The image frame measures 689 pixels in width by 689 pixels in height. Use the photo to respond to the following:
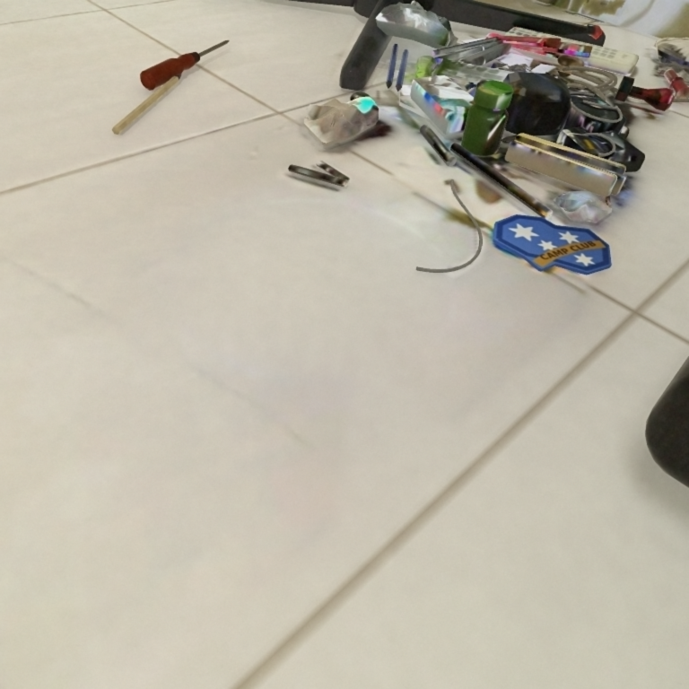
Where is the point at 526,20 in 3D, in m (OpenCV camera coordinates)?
(0.290, -0.517, 0.868)

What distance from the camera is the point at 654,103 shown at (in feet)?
2.349

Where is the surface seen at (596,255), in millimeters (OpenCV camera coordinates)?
(218, -78, 472)

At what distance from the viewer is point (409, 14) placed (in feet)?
2.414

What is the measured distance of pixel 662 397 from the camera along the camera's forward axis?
26.8 centimetres

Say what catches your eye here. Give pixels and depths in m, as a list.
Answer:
- metal nail clipper (336, 177): 0.525 m
- blue badge (578, 253): 0.472 m
- beige rectangular bar (575, 164): 0.531 m
- red handled screwdriver (162, 71): 0.644 m

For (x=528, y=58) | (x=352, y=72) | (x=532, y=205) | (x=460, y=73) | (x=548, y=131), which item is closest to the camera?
(x=532, y=205)

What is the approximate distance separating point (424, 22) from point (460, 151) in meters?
0.287

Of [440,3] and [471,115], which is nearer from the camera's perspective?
[471,115]

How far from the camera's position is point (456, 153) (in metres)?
0.578

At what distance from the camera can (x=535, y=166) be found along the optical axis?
556 millimetres

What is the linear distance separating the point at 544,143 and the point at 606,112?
0.116 metres

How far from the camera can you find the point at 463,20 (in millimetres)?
879

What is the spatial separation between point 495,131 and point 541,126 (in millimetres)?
80

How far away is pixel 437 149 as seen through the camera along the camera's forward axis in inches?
22.86

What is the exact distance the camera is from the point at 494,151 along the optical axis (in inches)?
23.30

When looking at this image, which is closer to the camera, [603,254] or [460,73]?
[603,254]

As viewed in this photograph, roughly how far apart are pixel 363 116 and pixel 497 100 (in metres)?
0.144
